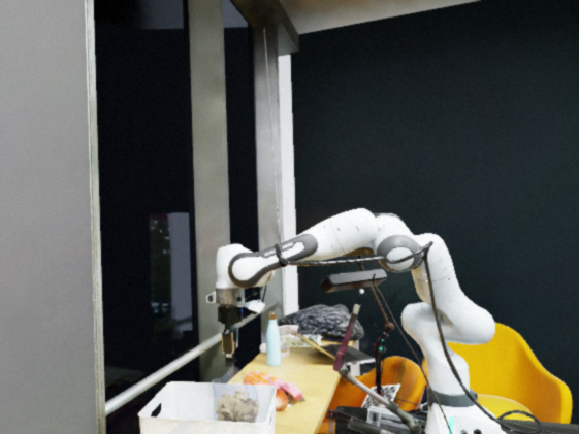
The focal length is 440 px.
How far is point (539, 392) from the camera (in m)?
2.24
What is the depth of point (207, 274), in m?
2.20
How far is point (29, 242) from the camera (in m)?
1.02
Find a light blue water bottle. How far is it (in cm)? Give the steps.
Position in the image: (275, 353)
Opposite edges: (273, 319), (273, 366)
Size in the image = 366 - 319 = 47 px
True size: about 22.9 cm
Depth = focal length * true size / size in the image = 440 * 22.9 / 47 = 214.4 cm
